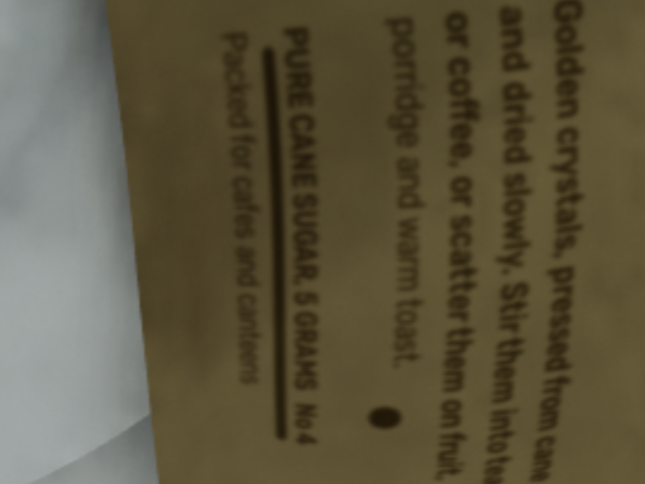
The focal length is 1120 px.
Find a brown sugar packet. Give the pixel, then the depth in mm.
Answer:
(388, 184), 85 mm

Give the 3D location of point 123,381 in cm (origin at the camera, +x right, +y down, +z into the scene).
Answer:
(-1.8, 1.3, 10.6)

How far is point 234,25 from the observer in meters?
0.08

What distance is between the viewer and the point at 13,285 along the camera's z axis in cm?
9.9

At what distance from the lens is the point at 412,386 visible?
0.10 meters

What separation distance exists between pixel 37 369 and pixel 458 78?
0.05m

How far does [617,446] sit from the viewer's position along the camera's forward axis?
0.10 meters

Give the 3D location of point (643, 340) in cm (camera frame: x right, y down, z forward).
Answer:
(2.7, 0.8, 9.4)

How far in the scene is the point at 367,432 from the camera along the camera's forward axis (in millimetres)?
98

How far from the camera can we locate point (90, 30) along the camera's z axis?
0.278 feet

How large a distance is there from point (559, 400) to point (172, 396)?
0.03 metres

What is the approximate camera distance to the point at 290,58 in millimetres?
80

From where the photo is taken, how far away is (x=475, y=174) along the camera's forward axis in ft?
0.28
